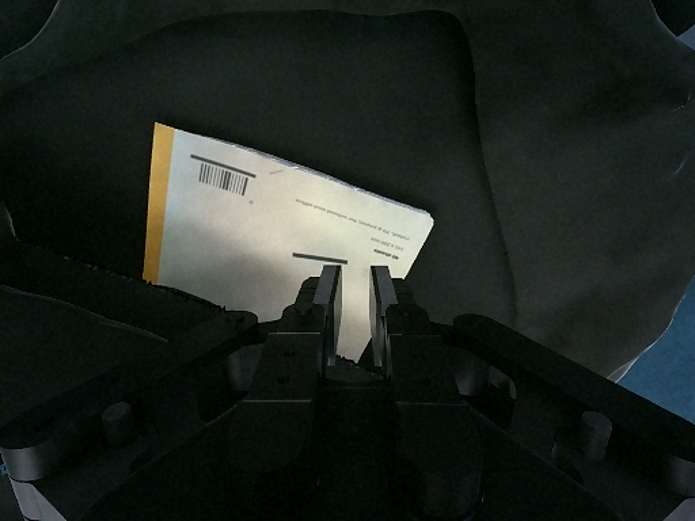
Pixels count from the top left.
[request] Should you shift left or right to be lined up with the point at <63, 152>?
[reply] left
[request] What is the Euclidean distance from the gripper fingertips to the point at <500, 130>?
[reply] 10.2 cm
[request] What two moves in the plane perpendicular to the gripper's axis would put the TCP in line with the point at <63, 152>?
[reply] left: 14.9 cm, up: 4.6 cm
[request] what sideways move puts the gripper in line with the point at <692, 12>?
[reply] right: 12.9 cm
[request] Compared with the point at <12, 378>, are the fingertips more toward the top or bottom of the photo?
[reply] top
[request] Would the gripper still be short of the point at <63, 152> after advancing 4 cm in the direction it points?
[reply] yes
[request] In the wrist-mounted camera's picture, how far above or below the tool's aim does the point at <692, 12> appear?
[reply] up: 10.1 cm
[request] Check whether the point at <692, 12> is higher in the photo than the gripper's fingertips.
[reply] yes
